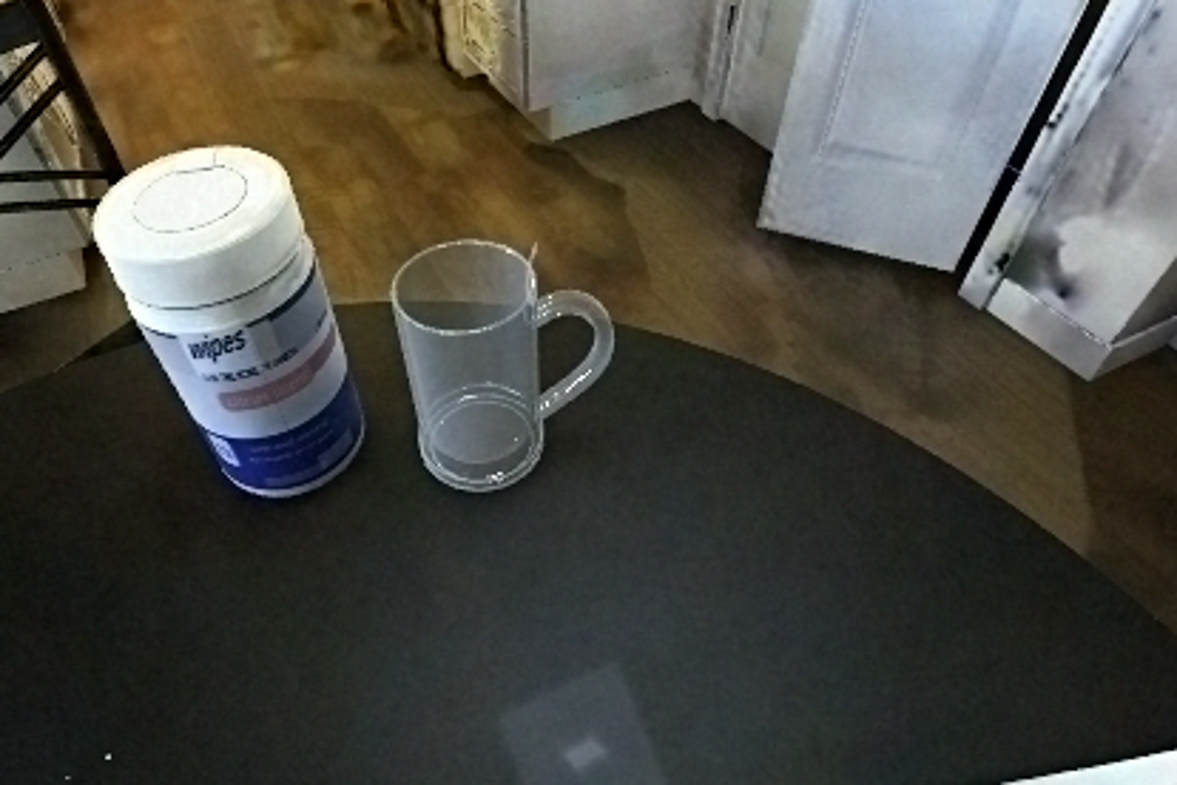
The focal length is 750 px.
1. Estimate depth: the clear mug.
494 mm
2. Tell me if the clear mug would slide into a 70 mm opening without touching the sides. (Y/N)
N
3. Measure the straight-line distance from the clear mug @ (479, 297) to the wipes canister @ (243, 348).
158 mm
4. What's the camera's distance to the black chair?
899 mm
5. For this image, determine the depth of the wipes canister @ (243, 348).
415 mm
